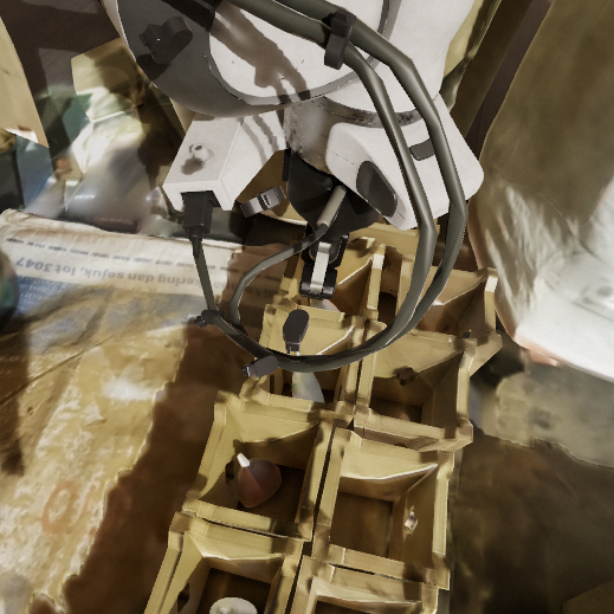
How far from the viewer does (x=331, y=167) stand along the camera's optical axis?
0.276m

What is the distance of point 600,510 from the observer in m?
0.446

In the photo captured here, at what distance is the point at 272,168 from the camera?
0.553 metres

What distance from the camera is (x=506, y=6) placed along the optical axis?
0.445m

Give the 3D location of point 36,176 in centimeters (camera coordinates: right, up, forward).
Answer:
(-38.5, 18.4, 68.3)

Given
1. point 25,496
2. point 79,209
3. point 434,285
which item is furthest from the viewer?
point 79,209

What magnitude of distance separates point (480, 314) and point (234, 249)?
32.1cm

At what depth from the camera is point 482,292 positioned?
451 mm

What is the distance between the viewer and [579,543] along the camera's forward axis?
1.406 ft

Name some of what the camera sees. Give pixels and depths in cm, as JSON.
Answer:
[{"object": "tan container", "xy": [258, 579], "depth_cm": 39.1}]

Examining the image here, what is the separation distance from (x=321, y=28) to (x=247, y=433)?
34.0cm

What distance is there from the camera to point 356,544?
0.413m

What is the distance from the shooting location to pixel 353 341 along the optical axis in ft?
1.329

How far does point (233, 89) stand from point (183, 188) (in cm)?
9.7

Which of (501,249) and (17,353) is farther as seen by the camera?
(17,353)

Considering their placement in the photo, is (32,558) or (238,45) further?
(32,558)

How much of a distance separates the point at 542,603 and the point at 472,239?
37.2cm

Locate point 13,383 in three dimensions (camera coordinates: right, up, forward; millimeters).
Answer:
(-315, -83, 506)
